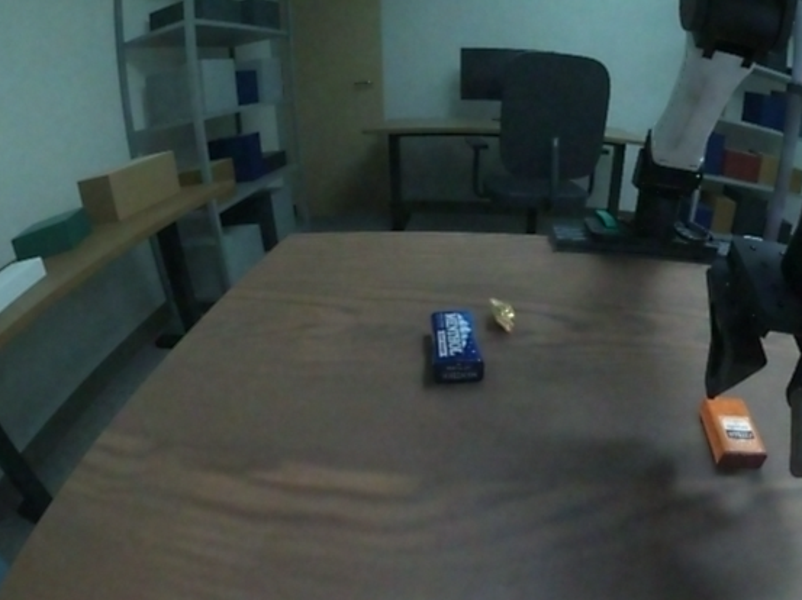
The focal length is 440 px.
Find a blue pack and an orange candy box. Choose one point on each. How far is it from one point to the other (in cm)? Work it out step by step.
Blue pack: pixel (457, 358), depth ≈ 33.1 cm
Orange candy box: pixel (731, 435), depth ≈ 26.2 cm
Difference across the image ≈ 20.2 cm
Depth difference = 33.1 − 26.2 = 6.9 cm
Total distance = √(difference across the image² + depth difference²) = √(20.2² + 6.9²) = 21.3 cm
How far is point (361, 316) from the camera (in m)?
0.43
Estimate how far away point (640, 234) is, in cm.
55.7
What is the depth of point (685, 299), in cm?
46.6
